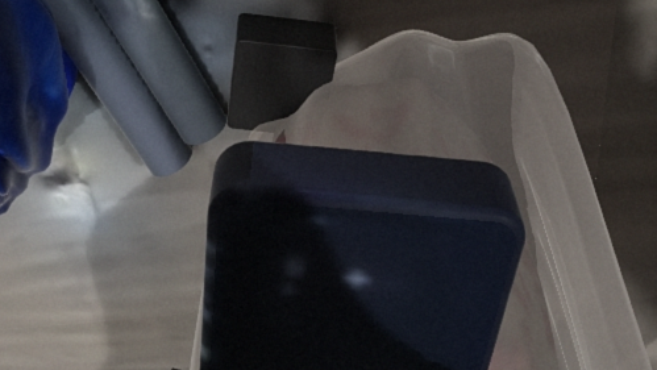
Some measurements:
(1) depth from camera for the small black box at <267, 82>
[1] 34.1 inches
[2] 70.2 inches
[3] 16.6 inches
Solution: [3] 16.6 inches
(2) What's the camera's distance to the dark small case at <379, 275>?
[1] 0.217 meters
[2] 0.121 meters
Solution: [2] 0.121 meters
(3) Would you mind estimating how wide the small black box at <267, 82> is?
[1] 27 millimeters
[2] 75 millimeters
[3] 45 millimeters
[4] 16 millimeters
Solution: [3] 45 millimeters
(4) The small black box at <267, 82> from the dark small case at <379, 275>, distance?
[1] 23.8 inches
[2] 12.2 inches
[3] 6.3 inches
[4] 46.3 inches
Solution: [2] 12.2 inches
